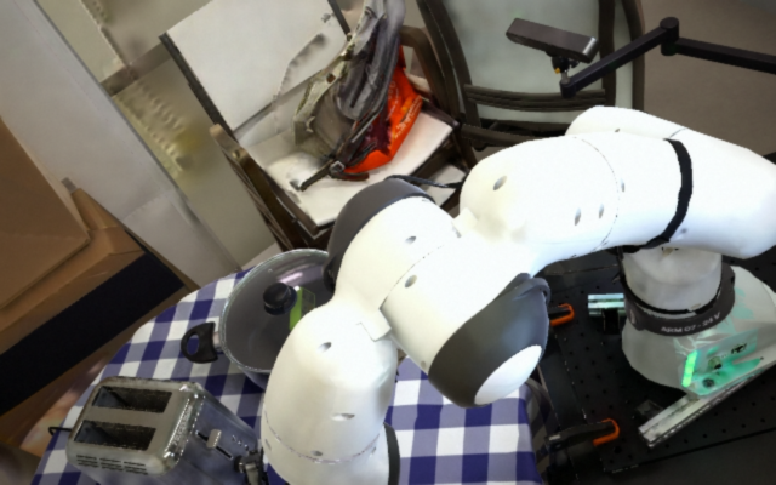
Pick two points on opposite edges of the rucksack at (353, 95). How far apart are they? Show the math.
Actual size ≈ 19.3 cm
Edges: (308, 85), (384, 103)
Size in pixels = √((384 - 308)² + (103 - 85)²) = 78 px
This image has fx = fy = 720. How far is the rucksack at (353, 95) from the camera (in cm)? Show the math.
Distance from the camera = focal length · actual size / size in pixels = 720 · 19.3 / 78 = 178.2 cm
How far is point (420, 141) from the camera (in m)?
1.785
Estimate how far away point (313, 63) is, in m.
2.024
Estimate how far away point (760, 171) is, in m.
0.685
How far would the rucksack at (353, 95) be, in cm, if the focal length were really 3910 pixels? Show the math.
Distance from the camera = focal length · actual size / size in pixels = 3910 · 19.3 / 78 = 967.5 cm
